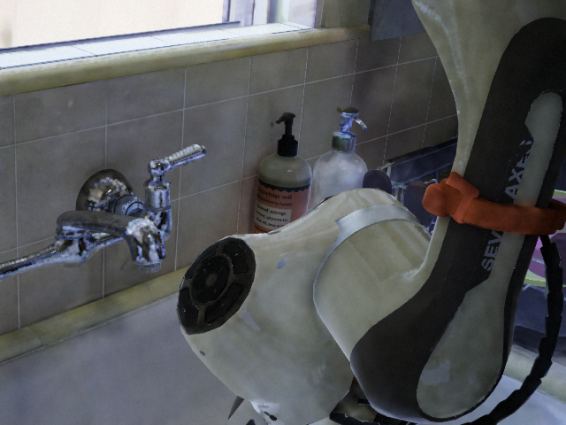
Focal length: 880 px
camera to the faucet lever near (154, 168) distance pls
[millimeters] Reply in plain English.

The faucet lever near (154, 168) has a depth from the camera of 863mm.

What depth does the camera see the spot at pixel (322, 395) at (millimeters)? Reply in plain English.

From the look of it, the spot at pixel (322, 395) is 621mm from the camera.

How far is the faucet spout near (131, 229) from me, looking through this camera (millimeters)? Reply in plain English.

In this image, the depth of the faucet spout near (131, 229) is roughly 692mm.

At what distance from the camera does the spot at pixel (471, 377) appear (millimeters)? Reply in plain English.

Along the camera's viewing axis, the spot at pixel (471, 377) is 525mm out.

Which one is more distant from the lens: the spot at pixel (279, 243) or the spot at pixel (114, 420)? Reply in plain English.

For the spot at pixel (279, 243) versus the spot at pixel (114, 420), the deeper object is the spot at pixel (114, 420).

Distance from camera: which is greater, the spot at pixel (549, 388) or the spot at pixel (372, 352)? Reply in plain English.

Of the pair the spot at pixel (549, 388) and the spot at pixel (372, 352), the one farther out is the spot at pixel (549, 388).

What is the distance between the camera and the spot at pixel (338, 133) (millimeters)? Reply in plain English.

From where the picture was taken, the spot at pixel (338, 133) is about 1087mm away.

